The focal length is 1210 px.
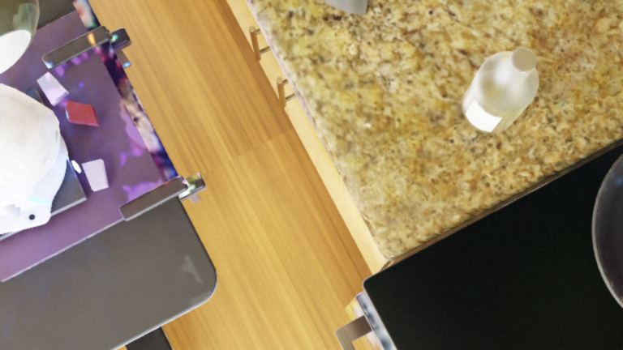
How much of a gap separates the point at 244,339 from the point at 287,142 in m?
0.42

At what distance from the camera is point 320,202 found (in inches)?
99.07

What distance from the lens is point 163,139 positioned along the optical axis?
2.54m

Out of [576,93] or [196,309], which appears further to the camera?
[196,309]

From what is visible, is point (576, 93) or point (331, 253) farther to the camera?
point (331, 253)

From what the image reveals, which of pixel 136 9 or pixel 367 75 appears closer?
pixel 367 75

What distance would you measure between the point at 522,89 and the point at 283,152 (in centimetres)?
113.9

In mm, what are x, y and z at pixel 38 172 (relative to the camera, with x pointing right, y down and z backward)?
(-300, -3, -1328)

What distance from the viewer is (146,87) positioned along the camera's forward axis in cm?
255.1

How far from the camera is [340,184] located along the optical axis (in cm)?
206.1

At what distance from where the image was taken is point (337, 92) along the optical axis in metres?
1.65

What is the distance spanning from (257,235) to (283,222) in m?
0.06

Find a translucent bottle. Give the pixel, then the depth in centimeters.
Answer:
[487,111], 151.4 centimeters

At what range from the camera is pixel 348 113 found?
5.405 ft

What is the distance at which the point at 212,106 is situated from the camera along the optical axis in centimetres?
254.5

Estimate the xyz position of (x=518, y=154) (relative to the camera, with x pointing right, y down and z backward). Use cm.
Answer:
(28.1, -2.8, -163.9)

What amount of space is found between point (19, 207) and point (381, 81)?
20.48 inches

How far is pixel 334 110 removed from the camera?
164.8cm
